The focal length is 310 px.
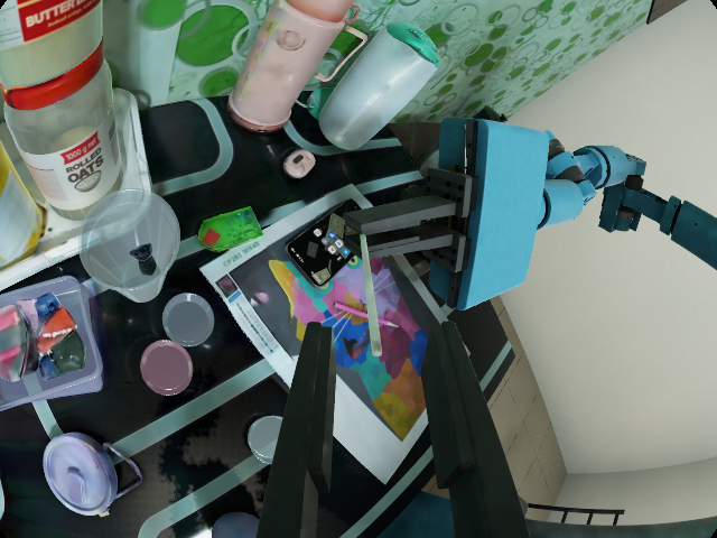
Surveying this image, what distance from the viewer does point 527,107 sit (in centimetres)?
145.7

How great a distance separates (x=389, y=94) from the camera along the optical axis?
403mm

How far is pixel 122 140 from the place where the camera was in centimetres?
32.0

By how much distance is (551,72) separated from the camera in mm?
1063

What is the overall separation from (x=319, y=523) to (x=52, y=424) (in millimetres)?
355

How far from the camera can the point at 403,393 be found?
448mm

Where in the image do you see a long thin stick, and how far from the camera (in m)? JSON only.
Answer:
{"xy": [375, 343], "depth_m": 0.090}

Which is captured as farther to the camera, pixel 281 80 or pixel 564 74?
pixel 564 74

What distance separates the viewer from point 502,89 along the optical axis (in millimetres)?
1062

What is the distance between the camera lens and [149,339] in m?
0.285

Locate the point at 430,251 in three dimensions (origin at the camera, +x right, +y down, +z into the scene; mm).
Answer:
(54, -13, 224)

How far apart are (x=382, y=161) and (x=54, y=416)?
69.0 cm

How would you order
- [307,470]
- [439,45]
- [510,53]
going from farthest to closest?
1. [510,53]
2. [439,45]
3. [307,470]

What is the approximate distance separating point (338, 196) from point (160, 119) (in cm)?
32.8

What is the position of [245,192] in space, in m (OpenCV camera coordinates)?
(-0.165, -0.112, 0.416)

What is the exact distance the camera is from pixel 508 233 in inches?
8.33

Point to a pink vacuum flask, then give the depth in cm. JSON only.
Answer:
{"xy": [286, 27], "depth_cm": 29.5}

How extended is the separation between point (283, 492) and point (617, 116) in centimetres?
197.7

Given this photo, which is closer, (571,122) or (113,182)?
(113,182)

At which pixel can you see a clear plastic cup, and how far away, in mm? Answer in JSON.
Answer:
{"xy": [112, 228], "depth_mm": 228}
